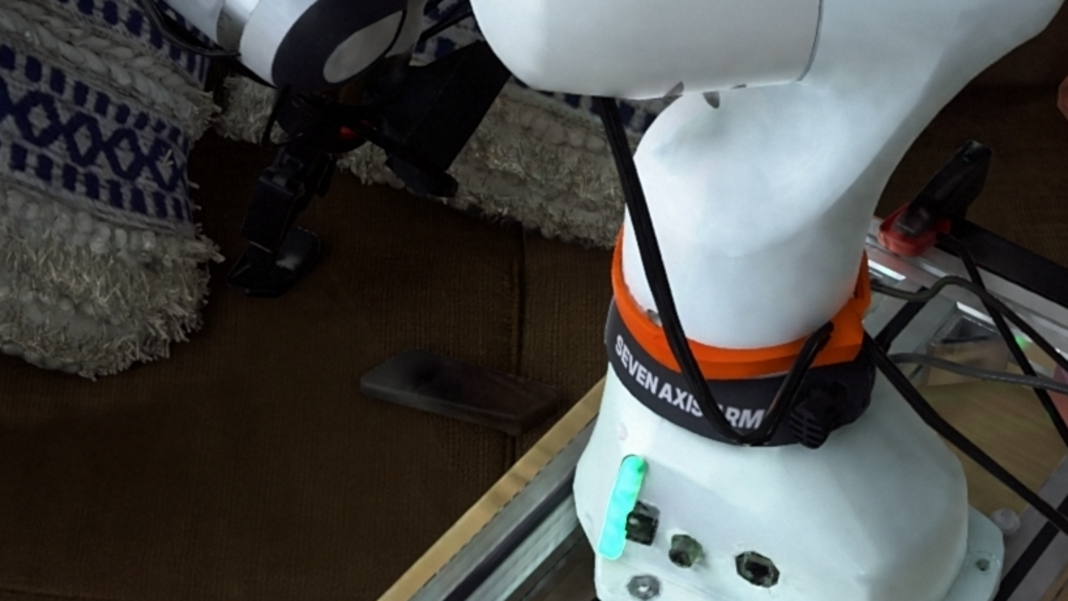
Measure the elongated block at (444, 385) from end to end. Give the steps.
True size ≈ 13.1 cm
Opposite edges: (376, 367), (552, 415)
Size in the image = √((552 - 376)² + (415 - 367)²) = 182 px
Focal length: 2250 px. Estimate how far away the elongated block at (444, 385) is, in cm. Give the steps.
Depth = focal length × true size / size in the image = 2250 × 13.1 / 182 = 162.0 cm
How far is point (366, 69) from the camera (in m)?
1.426
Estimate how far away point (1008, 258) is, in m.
1.325
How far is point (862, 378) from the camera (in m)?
1.050
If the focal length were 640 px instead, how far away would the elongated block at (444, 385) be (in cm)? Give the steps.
Depth = focal length × true size / size in the image = 640 × 13.1 / 182 = 46.1 cm
